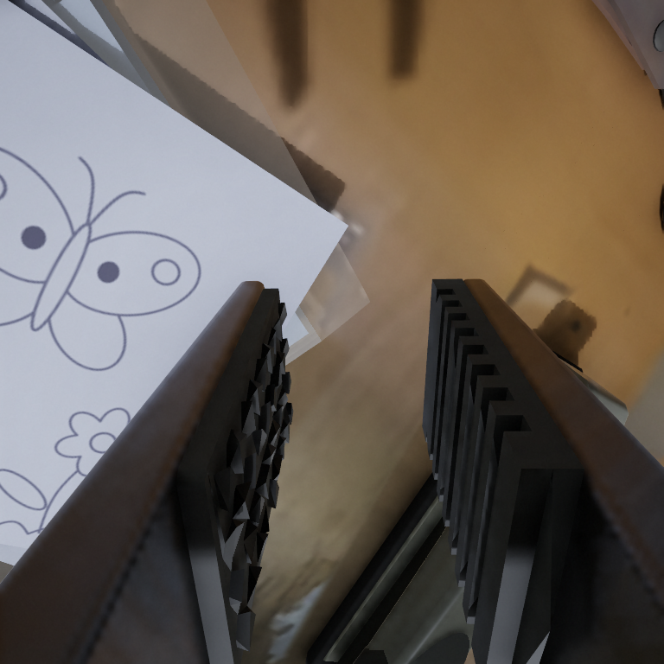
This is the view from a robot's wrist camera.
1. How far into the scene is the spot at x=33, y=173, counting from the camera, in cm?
10.2 cm
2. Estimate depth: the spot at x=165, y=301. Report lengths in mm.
121 mm
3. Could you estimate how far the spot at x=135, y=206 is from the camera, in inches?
4.3 in
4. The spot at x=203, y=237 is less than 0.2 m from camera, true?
yes
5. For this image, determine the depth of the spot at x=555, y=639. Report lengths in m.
0.036 m
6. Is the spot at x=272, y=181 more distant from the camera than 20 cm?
no
